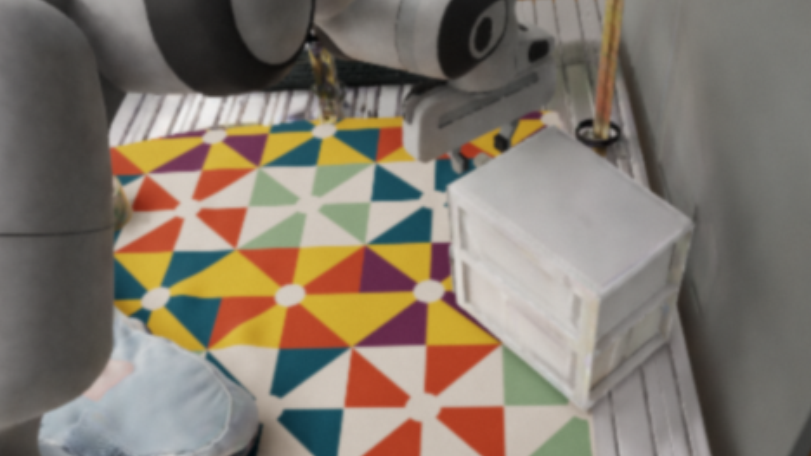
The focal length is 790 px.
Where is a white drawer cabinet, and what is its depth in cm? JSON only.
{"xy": [602, 290], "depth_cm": 76.0}
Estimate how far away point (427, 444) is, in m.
0.90
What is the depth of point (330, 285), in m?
1.08
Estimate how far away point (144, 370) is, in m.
0.86
